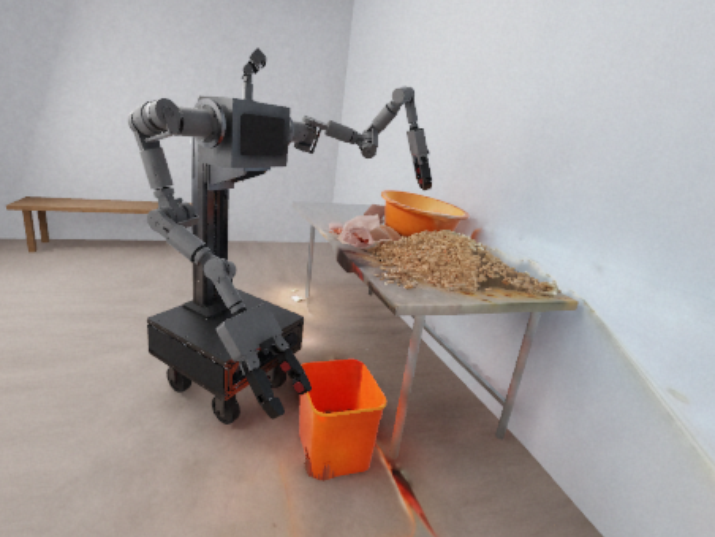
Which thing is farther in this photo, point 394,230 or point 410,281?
point 394,230

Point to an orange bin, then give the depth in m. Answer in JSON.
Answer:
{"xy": [345, 431], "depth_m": 1.453}

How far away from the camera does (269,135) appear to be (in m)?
1.445

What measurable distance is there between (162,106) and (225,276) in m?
0.531

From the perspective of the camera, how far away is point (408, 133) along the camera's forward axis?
182.6cm

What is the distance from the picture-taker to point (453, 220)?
6.675 ft

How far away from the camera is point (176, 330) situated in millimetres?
1604

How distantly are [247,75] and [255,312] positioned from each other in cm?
91.0

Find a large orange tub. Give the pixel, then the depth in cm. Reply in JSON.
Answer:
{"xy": [416, 211], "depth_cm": 194.3}

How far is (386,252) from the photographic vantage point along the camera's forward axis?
5.881 ft

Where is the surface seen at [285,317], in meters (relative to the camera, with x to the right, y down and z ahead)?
(-0.353, 0.241, 1.844)

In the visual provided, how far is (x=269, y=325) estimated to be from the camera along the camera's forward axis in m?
1.141

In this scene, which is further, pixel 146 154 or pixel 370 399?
pixel 370 399

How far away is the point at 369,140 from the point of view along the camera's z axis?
5.949ft

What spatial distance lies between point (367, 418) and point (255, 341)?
0.623 m

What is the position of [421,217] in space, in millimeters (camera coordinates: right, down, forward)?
(333, -264, 1987)

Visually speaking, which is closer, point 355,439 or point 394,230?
point 355,439

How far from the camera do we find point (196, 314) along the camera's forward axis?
1.753 meters

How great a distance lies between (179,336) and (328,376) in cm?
66.5
